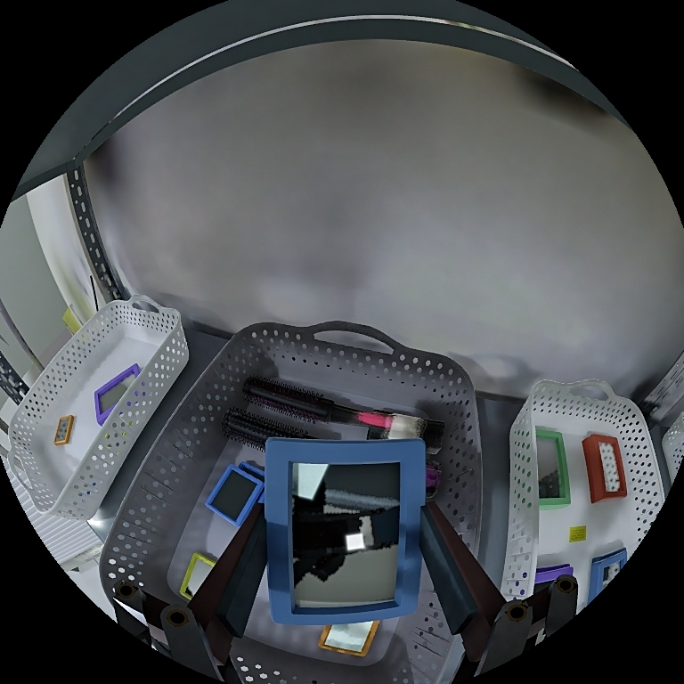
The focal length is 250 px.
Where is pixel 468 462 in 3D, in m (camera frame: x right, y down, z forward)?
(0.108, 0.103, 0.175)

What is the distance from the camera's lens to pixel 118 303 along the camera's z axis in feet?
1.079

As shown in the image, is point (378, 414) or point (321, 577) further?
point (378, 414)

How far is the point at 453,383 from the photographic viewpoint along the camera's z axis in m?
0.240

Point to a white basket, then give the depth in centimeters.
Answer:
(162, 372), 25.5 centimeters

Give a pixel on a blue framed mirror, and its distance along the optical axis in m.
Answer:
(338,533), 0.085 m

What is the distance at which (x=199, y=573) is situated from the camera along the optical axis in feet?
0.418

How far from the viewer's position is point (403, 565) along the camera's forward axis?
7.7 centimetres

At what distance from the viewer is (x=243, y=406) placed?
0.274 metres

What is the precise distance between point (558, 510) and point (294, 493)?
1.019ft

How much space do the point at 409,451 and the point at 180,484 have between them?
224 mm

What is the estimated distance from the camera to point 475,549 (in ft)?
0.356

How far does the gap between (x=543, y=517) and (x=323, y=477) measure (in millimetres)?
278

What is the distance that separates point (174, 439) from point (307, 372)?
0.175 meters

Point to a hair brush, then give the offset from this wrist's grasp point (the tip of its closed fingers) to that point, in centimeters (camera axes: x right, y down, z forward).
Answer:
(280, 394), offset (-6.8, -2.4, 16.4)

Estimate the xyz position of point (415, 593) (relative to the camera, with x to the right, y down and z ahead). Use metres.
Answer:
(0.035, 0.119, 0.070)

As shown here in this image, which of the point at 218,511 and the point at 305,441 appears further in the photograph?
the point at 218,511

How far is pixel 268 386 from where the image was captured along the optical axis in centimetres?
26.9

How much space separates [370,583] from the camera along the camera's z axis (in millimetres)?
75

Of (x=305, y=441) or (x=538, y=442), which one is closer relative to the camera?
(x=305, y=441)
